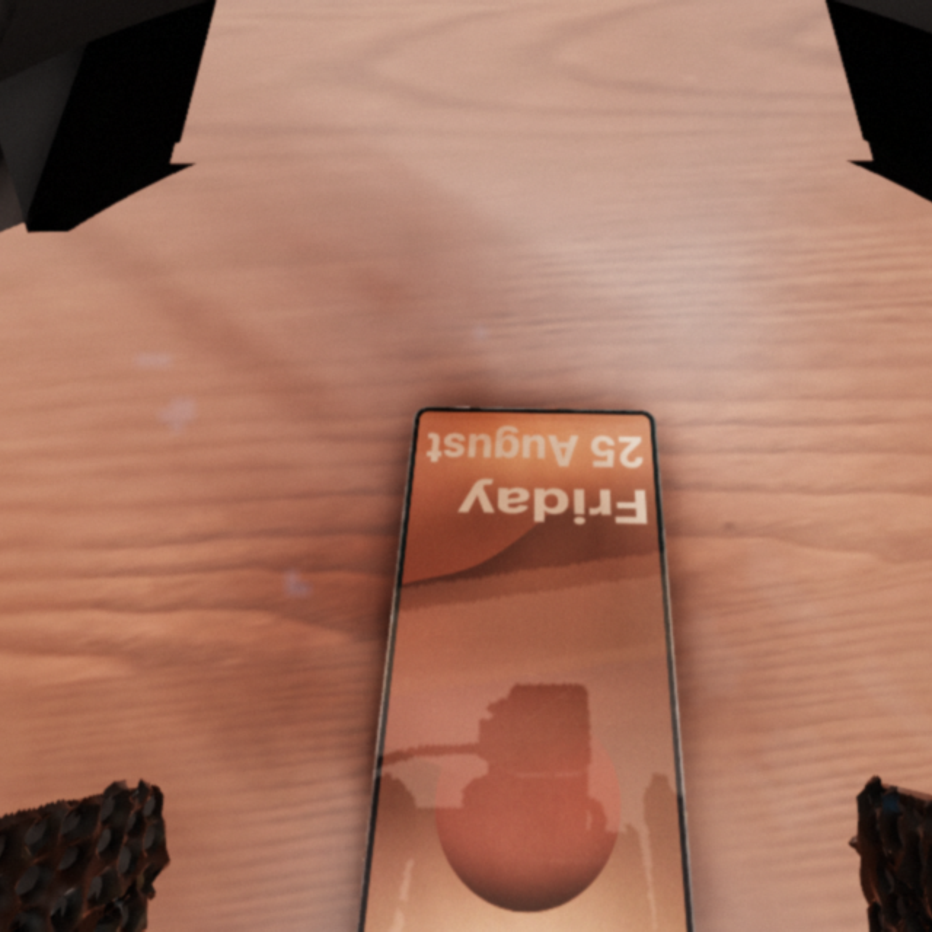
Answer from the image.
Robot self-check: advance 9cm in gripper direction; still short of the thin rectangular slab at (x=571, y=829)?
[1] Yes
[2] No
2
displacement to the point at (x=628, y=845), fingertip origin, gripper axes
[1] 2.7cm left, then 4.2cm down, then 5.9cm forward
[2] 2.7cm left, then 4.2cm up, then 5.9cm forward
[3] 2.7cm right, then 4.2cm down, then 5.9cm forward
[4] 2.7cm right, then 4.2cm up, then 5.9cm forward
3
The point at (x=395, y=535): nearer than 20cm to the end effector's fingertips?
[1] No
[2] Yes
2
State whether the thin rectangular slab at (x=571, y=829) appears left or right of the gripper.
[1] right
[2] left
1
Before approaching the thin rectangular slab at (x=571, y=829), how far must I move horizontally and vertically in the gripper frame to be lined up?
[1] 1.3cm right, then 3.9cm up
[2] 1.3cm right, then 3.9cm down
2
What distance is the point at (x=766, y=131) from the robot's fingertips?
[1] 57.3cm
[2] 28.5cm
2
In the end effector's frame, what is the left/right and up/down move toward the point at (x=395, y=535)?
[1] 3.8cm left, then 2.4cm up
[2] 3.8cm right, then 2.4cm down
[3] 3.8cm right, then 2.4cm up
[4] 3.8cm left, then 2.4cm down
1
